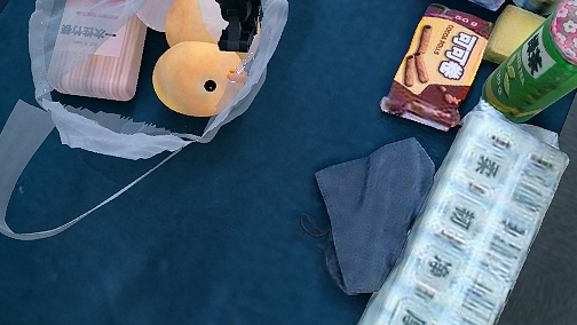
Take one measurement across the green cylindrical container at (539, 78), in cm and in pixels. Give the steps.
Real span ≈ 6.9 cm
Edges: (513, 51), (559, 98)
Apparent span = √((559 - 513)² + (98 - 51)²) = 66 px
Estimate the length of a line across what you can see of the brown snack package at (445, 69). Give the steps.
Real span ≈ 8.7 cm
Edges: (405, 55), (473, 79)
Apparent span = √((473 - 405)² + (79 - 55)²) = 72 px
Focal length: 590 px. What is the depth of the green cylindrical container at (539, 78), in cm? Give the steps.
Depth = focal length · real span / apparent span = 590 · 6.9 / 66 = 61.7 cm
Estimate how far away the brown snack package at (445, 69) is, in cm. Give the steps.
Depth = focal length · real span / apparent span = 590 · 8.7 / 72 = 71.3 cm
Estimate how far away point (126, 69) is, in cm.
69.2
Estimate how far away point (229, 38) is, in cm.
49.2
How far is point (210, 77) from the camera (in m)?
0.641
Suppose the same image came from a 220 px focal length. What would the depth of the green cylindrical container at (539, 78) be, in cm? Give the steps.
Depth = focal length · real span / apparent span = 220 · 6.9 / 66 = 23.0 cm
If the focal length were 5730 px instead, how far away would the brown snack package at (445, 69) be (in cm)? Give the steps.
Depth = focal length · real span / apparent span = 5730 · 8.7 / 72 = 692.4 cm
